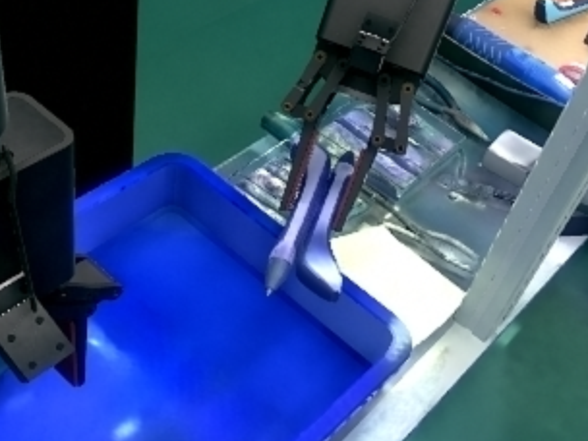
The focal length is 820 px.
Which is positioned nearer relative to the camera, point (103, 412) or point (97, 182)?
point (103, 412)

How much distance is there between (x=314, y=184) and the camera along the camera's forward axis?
2.263 feet

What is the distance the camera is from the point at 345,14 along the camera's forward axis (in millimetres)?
647

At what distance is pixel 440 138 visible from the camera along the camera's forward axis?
93.9 centimetres

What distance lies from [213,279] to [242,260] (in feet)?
0.12

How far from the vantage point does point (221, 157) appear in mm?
1935

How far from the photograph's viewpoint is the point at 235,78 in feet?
7.06

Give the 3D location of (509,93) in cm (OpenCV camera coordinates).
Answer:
(26.3, -15.4, 100.5)

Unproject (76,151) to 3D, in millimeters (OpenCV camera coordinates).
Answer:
(-296, -92, 1121)

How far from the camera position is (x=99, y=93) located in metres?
1.09

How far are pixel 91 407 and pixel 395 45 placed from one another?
0.37 metres

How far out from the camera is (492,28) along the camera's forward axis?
113.8cm

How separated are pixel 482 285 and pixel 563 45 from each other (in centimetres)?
55.1

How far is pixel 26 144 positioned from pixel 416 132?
639 millimetres

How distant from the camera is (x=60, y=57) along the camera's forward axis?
99.4cm

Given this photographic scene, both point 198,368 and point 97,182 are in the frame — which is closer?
point 198,368

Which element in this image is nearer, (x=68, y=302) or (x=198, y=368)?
(x=68, y=302)
